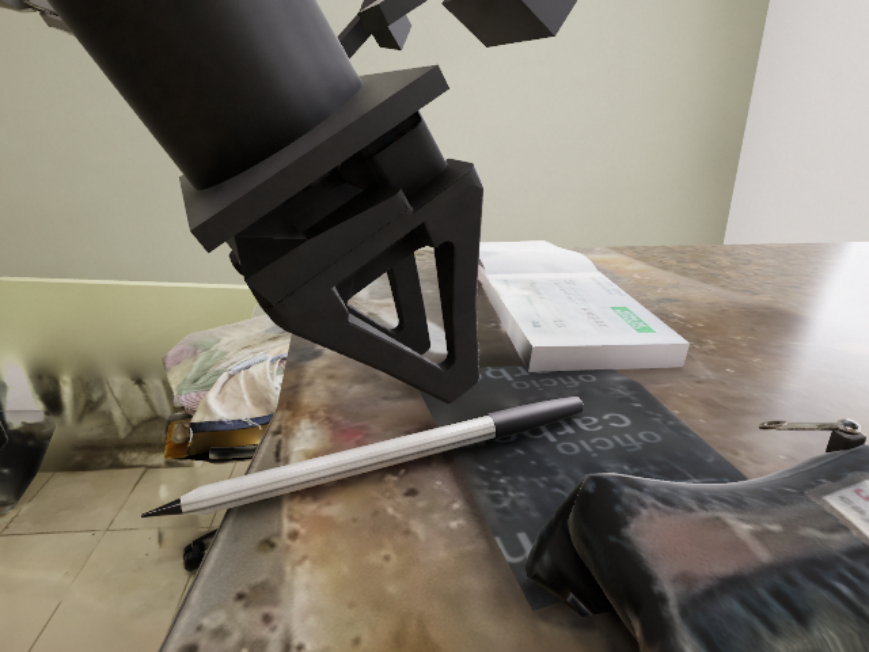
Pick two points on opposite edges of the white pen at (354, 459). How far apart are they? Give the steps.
Real size ~ 13.7 cm
Opposite edges: (141, 516), (494, 423)
Size in pixels = sqrt((494 - 141)**2 + (516 - 423)**2) = 365 px
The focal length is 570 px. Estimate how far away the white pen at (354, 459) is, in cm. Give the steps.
Depth = focal length * real size / size in pixels = 570 * 13.7 / 365 = 21.4 cm
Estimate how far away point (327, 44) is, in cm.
14.6
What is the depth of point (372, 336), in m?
0.164
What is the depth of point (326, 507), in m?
0.210
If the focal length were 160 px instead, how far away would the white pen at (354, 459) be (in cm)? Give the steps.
Depth = focal length * real size / size in pixels = 160 * 13.7 / 365 = 6.0 cm
